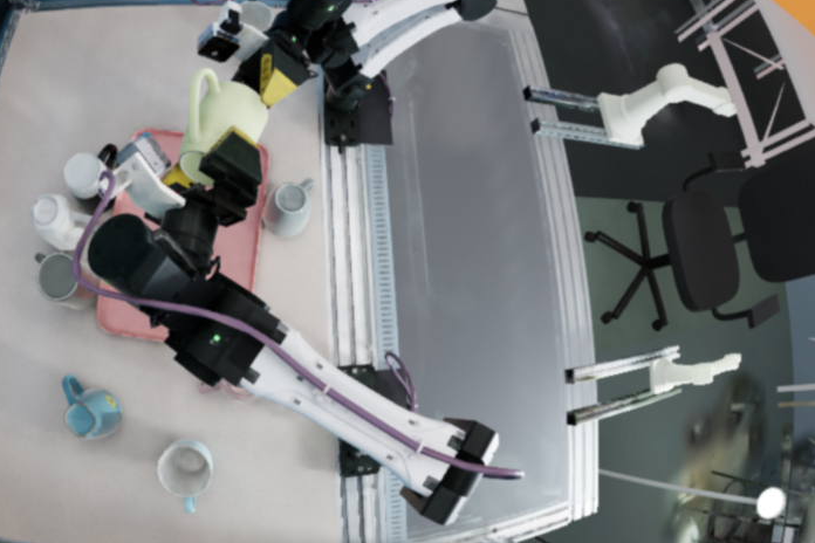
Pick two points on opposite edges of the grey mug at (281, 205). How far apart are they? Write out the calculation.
Physical span ≈ 7.4 cm
Endpoints: (265, 203), (310, 209)
Apparent span = √((310 - 265)² + (209 - 203)²) = 45 px
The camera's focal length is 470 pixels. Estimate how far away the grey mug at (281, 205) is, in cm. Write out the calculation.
Depth = focal length · physical span / apparent span = 470 · 7.4 / 45 = 77.3 cm
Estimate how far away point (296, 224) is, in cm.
76.1
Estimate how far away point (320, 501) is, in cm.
71.2
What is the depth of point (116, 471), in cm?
64.7
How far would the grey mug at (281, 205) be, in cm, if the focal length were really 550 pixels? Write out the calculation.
Depth = focal length · physical span / apparent span = 550 · 7.4 / 45 = 90.4 cm
